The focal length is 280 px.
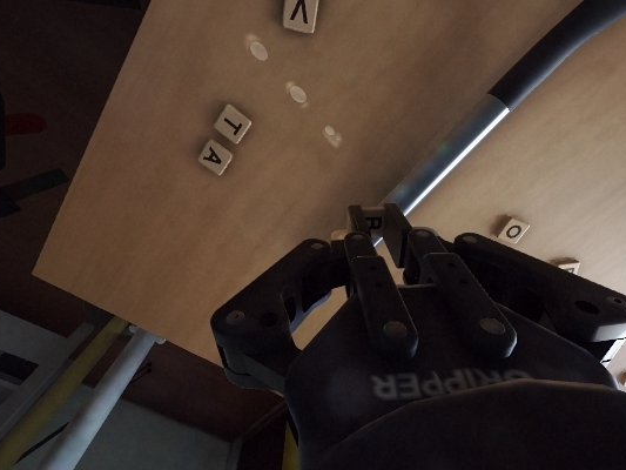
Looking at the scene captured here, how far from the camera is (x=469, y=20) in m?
0.165

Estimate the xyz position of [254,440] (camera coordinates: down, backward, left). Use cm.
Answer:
(116.2, -161.8, 33.0)

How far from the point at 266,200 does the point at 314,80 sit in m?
0.090

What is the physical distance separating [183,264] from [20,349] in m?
1.376

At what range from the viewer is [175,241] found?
240 mm

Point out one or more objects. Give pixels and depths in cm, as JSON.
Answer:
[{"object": "dark grey spatula", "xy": [448, 155], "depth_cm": 17.6}]

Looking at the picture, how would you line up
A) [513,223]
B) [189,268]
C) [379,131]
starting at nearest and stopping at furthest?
[379,131] < [513,223] < [189,268]

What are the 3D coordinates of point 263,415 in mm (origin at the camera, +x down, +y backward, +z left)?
(1028, -1626, 278)

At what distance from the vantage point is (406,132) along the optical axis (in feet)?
0.639

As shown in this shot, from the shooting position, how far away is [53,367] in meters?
1.127

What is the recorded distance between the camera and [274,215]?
0.227 meters

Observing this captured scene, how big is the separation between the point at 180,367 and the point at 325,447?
166.2 cm

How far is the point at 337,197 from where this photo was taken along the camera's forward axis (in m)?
0.219

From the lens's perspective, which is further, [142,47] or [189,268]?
[189,268]

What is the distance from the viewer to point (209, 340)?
0.294 metres

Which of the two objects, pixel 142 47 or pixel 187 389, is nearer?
pixel 142 47

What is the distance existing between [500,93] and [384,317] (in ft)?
0.523

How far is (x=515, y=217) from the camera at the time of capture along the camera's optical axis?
22.3 cm
